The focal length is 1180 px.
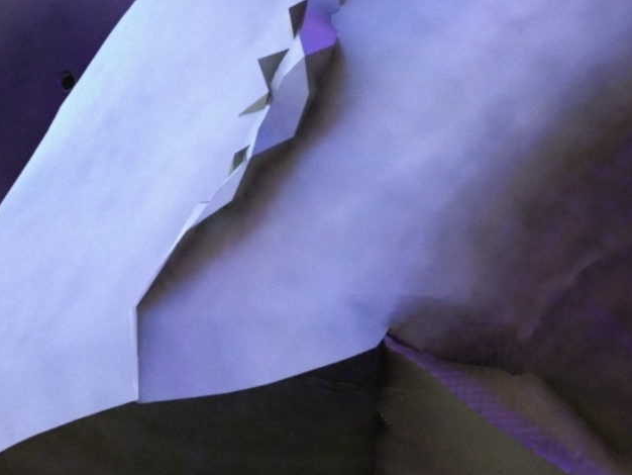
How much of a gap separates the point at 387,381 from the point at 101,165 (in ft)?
0.122

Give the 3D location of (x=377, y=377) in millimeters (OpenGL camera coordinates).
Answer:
(5, -11, -95)

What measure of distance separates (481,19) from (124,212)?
0.035 metres

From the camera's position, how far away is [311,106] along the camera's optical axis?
4.01 inches

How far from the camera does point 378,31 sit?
103 mm

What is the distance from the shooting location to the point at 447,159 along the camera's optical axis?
0.311ft

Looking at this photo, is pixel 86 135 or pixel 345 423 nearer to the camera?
pixel 345 423

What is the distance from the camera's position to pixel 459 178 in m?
0.094

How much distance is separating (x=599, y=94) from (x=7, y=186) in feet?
0.725

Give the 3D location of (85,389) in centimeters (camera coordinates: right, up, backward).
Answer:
(-1.9, -1.2, -9.6)

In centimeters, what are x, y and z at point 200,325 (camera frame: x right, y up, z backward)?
(-0.9, -0.7, -9.5)

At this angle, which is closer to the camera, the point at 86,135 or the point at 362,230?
the point at 362,230

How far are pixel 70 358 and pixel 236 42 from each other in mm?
33

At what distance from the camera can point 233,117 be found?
103 mm

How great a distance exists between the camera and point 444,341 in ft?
0.306

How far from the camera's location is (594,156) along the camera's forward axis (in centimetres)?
9.4

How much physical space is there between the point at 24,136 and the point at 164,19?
7.05 inches

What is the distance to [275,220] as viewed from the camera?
98mm

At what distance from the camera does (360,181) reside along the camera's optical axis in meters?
0.097
